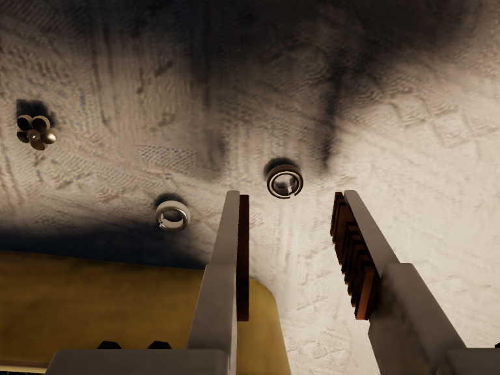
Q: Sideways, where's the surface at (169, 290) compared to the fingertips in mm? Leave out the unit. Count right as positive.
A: -45
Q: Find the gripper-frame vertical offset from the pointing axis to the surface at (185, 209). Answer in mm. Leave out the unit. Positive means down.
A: 10
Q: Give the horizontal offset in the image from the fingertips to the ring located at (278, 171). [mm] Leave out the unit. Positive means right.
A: -3
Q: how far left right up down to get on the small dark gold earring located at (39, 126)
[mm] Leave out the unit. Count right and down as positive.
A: -80, -25
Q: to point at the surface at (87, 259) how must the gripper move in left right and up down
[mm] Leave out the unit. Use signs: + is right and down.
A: -82, 38
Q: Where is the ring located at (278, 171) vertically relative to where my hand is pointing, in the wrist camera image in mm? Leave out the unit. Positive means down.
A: -7
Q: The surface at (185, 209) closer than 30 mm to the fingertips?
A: no
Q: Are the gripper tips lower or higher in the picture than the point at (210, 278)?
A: higher
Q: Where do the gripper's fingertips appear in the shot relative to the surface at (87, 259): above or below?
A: above
